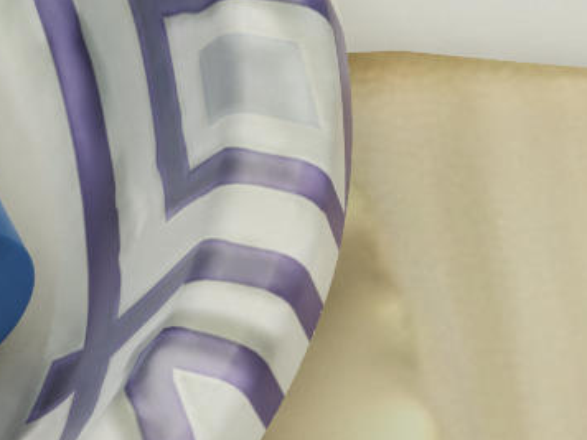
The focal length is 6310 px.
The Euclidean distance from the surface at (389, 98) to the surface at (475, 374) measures 0.033 m.
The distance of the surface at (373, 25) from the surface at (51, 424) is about 0.064 m.
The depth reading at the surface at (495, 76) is 0.618 m.
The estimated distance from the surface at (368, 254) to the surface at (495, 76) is 0.024 m.
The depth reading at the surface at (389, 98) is 0.617 m.
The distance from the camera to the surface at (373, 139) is 0.614 m.
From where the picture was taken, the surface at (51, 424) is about 0.589 m away.
